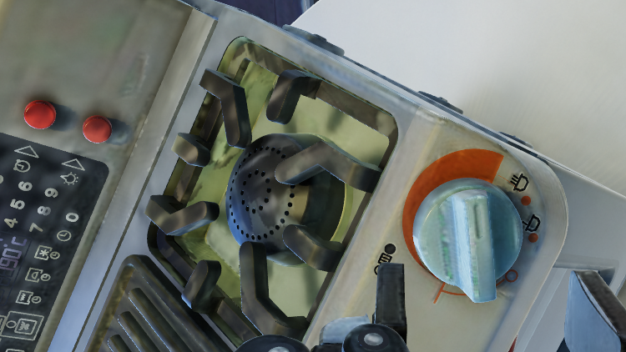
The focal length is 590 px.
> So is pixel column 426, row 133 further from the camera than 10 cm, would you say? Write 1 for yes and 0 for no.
1
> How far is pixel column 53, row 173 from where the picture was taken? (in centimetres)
34.6 cm
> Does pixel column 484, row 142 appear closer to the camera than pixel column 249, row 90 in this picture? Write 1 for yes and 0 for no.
1
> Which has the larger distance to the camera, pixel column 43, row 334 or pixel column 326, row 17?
pixel column 326, row 17
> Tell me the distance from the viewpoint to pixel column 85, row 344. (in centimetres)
35.3 cm
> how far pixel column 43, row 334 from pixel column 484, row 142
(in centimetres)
29.2 cm
